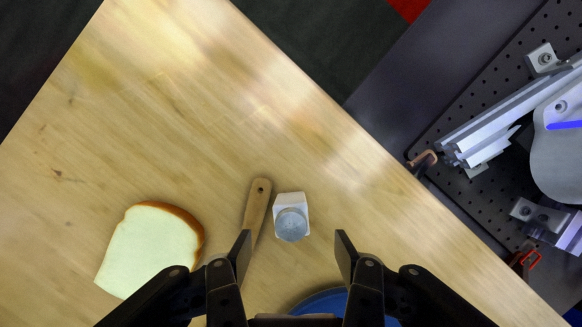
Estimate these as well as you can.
The range from the camera to the point at [252, 16] is 0.966 m.
From where the picture was taken, the point at [9, 82] is about 1.004 m away.
Comparing the white salt shaker at [296, 201] and the wooden spatula at [251, 219], the more distant object is the wooden spatula.
From the camera, the point at [355, 52] is more distant than the point at [47, 217] by 0.752 m.
The point at [500, 299] appears at a camera distance of 0.247 m.
From the look of it, the point at [524, 238] is 0.318 m from the camera.
The distance between the lens and the point at [529, 301] is 0.248 m.
